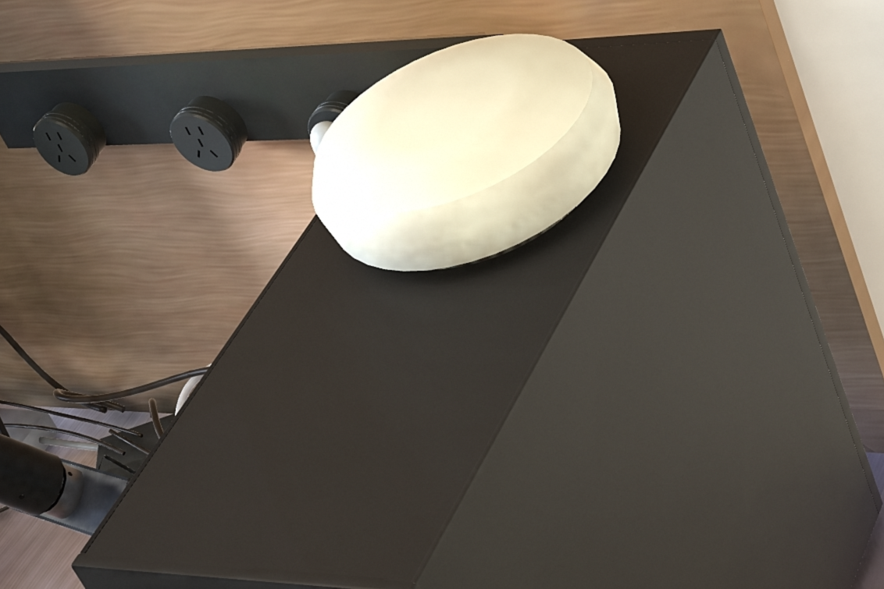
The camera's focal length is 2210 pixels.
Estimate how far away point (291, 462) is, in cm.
113.7
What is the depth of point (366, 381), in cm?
116.9
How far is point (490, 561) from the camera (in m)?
1.088
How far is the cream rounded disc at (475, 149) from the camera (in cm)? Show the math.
Real size ≈ 17.9 cm
Edge pixels: (319, 218), (613, 89)
Size in pixels = √((613 - 319)² + (218 - 89)²) = 321 px
Distance = focal length · real size / size in pixels = 2210 · 17.9 / 321 = 123.2 cm
